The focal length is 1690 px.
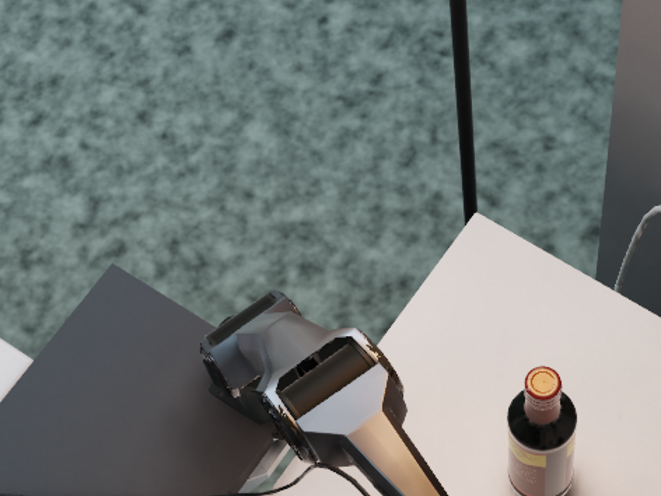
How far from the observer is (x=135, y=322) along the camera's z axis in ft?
5.726

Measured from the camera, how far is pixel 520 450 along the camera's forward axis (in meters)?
1.533

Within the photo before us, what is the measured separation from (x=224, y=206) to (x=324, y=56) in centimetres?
31.7

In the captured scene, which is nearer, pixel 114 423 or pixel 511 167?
pixel 114 423

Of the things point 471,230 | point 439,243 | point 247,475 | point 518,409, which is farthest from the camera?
point 439,243

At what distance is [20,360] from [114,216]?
3.169 feet

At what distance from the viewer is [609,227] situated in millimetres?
2026

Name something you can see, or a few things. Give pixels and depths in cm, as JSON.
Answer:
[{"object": "dark soy sauce bottle", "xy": [546, 432], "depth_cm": 150.1}]

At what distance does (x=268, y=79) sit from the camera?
2.804 m

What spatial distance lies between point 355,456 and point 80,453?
1.679 feet

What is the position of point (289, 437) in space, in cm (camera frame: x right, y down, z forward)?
(-3.2, 14.6, 129.9)

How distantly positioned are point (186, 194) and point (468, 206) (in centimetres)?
68.2

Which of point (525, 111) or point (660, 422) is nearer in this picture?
point (660, 422)

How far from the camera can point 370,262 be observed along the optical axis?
8.633ft

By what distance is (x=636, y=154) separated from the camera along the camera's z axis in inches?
72.63

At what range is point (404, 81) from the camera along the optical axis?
2774 mm

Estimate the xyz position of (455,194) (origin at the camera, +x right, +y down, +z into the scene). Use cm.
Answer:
(19.8, -8.5, 267.0)

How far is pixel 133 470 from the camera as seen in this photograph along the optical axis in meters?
1.672
